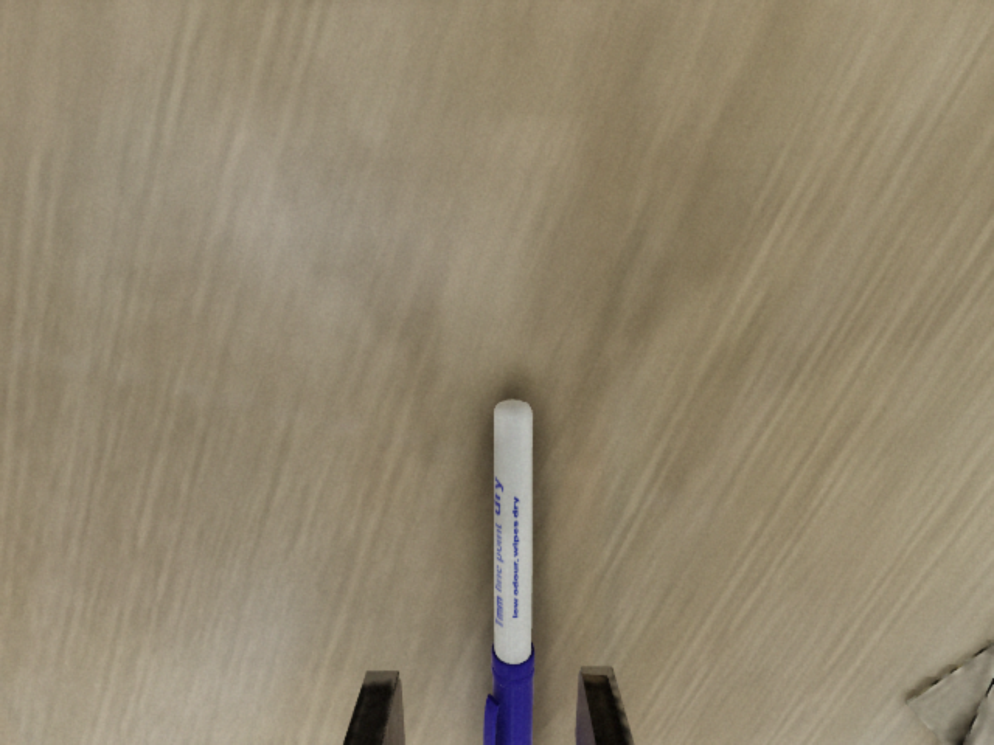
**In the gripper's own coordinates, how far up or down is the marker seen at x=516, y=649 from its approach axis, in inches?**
You'd move 0.6 inches down.

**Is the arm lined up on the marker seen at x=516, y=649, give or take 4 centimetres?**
Yes.

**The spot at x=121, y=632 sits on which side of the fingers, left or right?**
The spot at x=121, y=632? left.

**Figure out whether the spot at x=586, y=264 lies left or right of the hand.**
Confirmed: right.

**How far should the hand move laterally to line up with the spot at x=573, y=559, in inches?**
Something like 1.0 inches to the right.

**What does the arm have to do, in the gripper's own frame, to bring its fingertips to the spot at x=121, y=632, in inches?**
It's 4.7 inches to the left, 0.9 inches down and 1.6 inches forward in the gripper's frame.

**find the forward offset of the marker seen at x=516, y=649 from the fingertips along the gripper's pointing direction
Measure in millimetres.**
The marker seen at x=516, y=649: 28 millimetres.

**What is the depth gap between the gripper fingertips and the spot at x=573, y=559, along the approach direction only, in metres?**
Approximately 0.040 metres.

